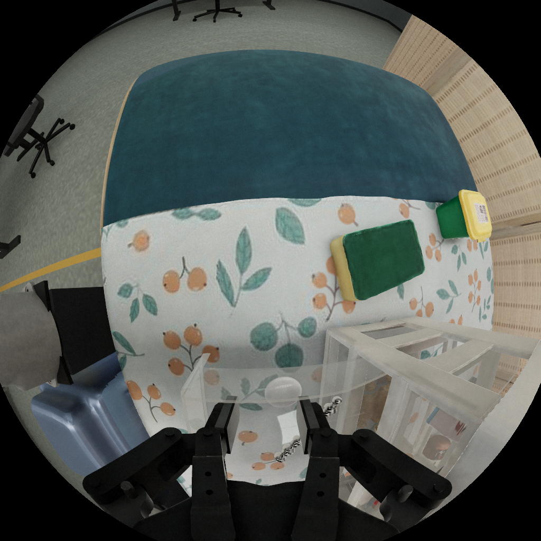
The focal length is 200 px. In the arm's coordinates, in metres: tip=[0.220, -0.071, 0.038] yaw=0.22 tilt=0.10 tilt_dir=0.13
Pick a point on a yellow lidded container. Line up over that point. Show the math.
Yellow lidded container: pixel (449, 222)
Spot straight below the gripper: (265, 395)
Offset right in the image: about 0.278 m
Offset up in the image: about 0.168 m
Image right, in the arm's axes = (cos(yaw), sin(yaw)) = (cos(0.22), sin(0.22)) = (0.976, 0.218)
Image up, in the arm's axes = (-sin(yaw), cos(yaw)) = (-0.218, 0.976)
Move = offset right * image right + offset up * image up = 0.278 * (0.976, 0.218) + 0.168 * (-0.218, 0.976) = (0.235, 0.225) m
Goal = tip + move = (0.220, -0.071) + (0.235, 0.225) = (0.455, 0.154) m
Length of the move = sqrt(0.235^2 + 0.225^2) = 0.325 m
Already lined up (within 0.02 m)? 0.325 >= 0.02, so no
